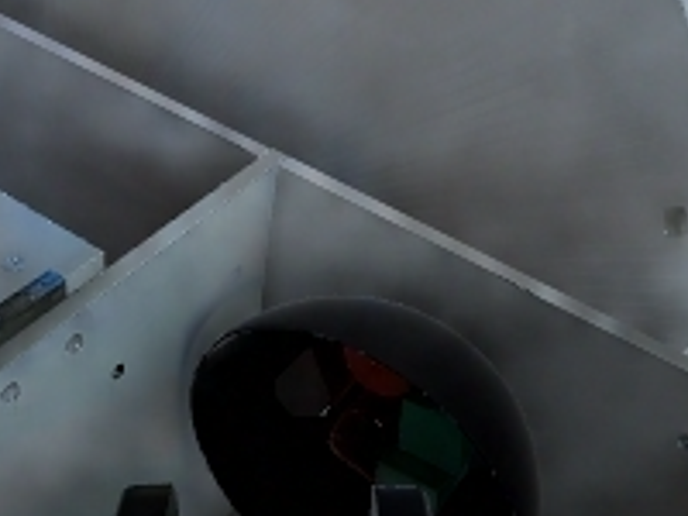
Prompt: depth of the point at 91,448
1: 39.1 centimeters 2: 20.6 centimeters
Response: 1

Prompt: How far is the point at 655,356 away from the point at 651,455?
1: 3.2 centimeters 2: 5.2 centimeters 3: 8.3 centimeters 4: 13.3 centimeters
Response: 2

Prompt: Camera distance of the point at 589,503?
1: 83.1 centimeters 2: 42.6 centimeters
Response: 2

